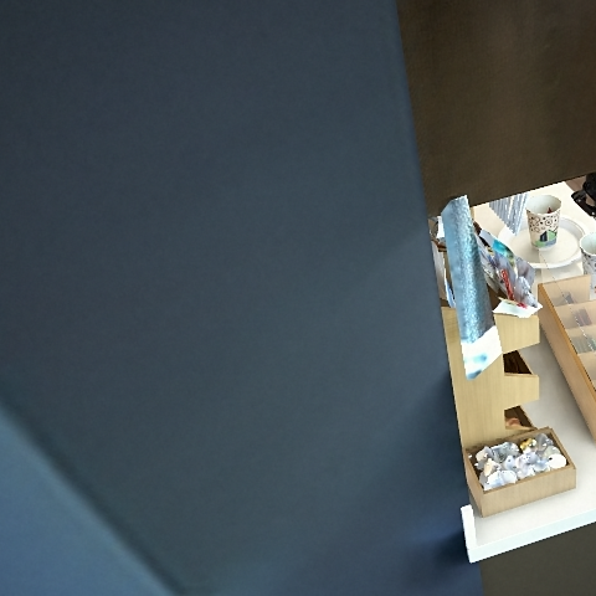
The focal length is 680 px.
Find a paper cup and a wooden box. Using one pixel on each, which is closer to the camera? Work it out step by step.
Paper cup: pixel (540, 222), depth ~ 159.2 cm
Wooden box: pixel (502, 499), depth ~ 110.8 cm
Comparison: 110.8 < 159.2
Answer: wooden box
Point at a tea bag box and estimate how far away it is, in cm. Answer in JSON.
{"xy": [586, 301], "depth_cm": 120.0}
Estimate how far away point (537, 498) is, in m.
1.13
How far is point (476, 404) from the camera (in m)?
1.10
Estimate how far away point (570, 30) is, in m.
0.65
